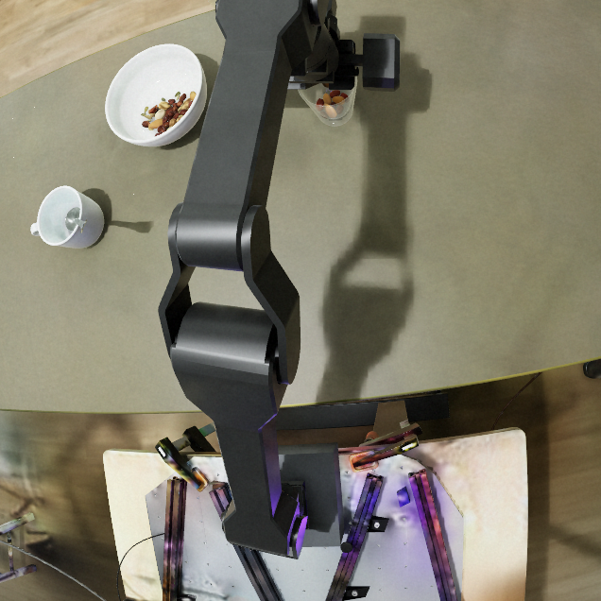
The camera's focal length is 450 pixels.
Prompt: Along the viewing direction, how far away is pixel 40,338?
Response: Approximately 656mm

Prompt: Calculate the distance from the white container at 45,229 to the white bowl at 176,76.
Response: Approximately 312mm

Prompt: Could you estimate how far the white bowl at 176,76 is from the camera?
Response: Approximately 610mm

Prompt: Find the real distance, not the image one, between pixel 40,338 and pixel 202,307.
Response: Approximately 525mm

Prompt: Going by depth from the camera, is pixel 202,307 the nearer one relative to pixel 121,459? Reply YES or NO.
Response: YES

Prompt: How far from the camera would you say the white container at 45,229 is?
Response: Approximately 596mm

